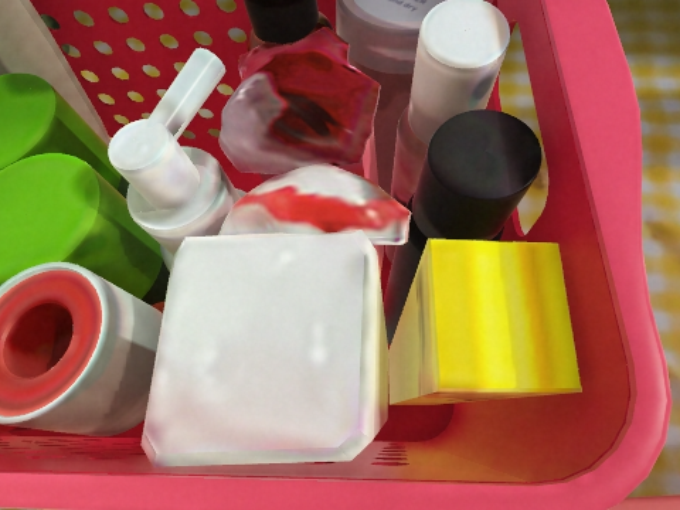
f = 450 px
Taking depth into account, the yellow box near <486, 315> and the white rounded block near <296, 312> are 4 cm apart.
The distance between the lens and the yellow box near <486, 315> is 9 cm.
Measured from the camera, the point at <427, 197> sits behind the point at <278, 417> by 3 cm.
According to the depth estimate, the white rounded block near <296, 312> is 9 cm from the camera.
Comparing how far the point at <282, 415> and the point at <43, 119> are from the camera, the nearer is the point at <282, 415>.
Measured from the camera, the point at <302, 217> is 10 cm away.
